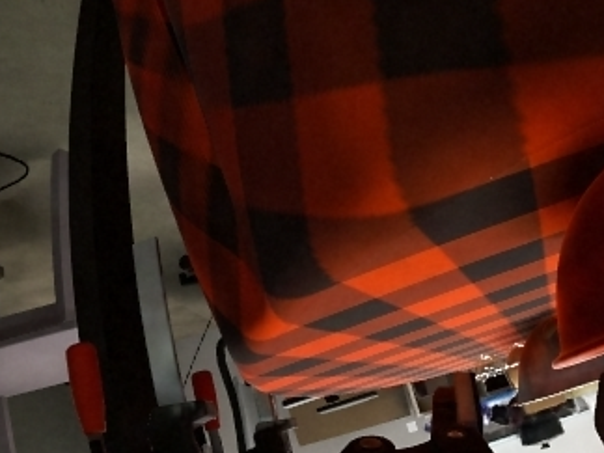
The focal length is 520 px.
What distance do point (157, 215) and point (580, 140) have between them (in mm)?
1585

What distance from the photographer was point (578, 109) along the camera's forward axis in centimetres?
11.4

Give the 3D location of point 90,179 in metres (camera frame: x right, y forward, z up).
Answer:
(-0.201, 0.468, 0.050)

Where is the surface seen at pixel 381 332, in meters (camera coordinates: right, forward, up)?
(0.049, 0.315, -0.066)

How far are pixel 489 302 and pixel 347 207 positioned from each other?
191mm

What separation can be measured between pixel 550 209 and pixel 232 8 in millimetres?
143

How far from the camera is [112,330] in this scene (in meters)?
0.422

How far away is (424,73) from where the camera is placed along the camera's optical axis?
0.441 ft

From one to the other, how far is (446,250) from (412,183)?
0.193ft

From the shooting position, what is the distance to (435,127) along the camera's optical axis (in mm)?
134

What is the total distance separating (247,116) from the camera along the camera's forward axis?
0.194m

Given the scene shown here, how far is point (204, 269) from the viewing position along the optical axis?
0.294 m

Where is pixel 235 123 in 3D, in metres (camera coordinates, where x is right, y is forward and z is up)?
(-0.027, 0.201, 0.040)

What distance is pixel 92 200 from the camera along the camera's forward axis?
1.508ft

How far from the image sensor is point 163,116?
319mm

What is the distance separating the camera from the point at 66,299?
103.6cm
